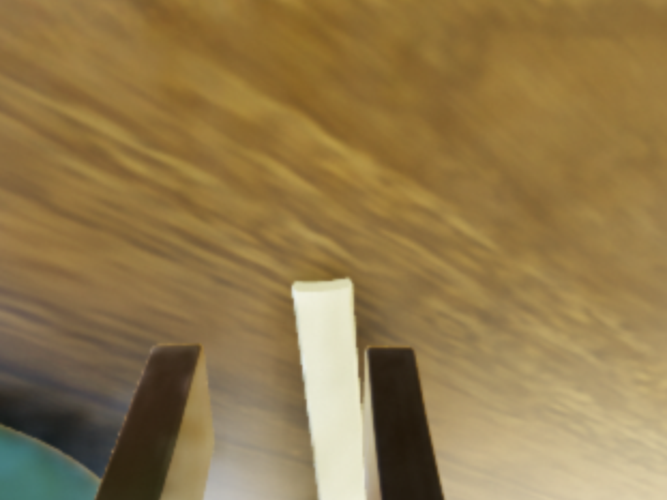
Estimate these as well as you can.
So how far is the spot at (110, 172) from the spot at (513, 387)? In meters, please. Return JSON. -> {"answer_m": 0.096}
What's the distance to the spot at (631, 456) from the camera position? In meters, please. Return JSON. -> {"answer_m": 0.163}
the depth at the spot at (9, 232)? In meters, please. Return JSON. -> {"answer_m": 0.100}
